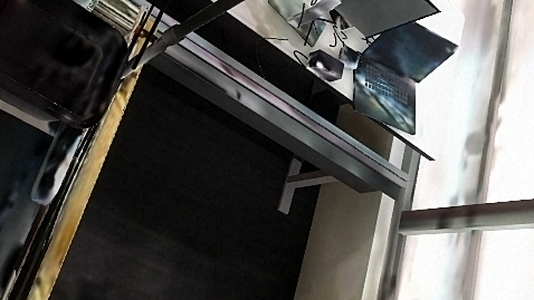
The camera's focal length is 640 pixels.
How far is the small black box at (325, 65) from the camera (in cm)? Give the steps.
Real span: about 14.1 cm
Edges: (308, 56), (341, 75)
Span in pixels = sqrt((341 - 308)^2 + (75 - 56)^2) = 38 px
Distance from the camera = focal length * real span / span in pixels = 640 * 14.1 / 38 = 237.5 cm
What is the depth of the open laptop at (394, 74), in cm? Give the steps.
Real span: about 38.9 cm
Edges: (372, 118), (421, 25)
Span in pixels = sqrt((421 - 372)^2 + (118 - 25)^2) = 105 px
Distance from the camera = focal length * real span / span in pixels = 640 * 38.9 / 105 = 237.1 cm
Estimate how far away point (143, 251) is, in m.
2.664
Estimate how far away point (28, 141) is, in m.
1.694
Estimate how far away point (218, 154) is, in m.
2.959
